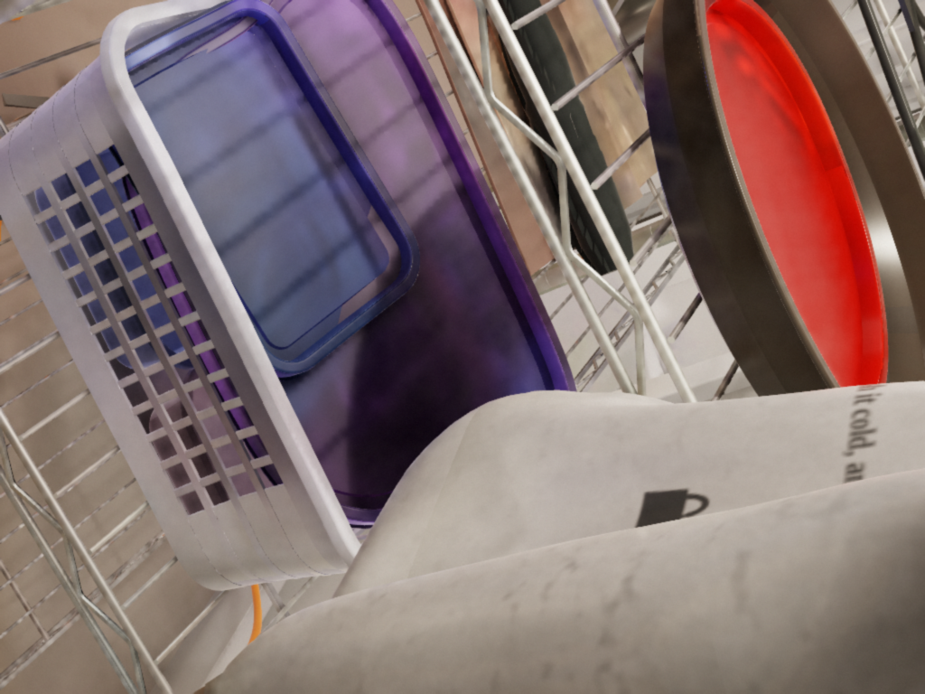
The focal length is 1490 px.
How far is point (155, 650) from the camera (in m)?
1.630
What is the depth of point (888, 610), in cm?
24.3
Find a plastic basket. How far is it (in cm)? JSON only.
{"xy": [227, 551], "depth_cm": 69.7}
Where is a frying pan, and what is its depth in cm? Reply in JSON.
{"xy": [692, 103], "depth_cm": 52.0}
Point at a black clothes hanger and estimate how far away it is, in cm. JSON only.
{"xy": [886, 56], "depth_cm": 91.5}
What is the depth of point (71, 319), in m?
0.693
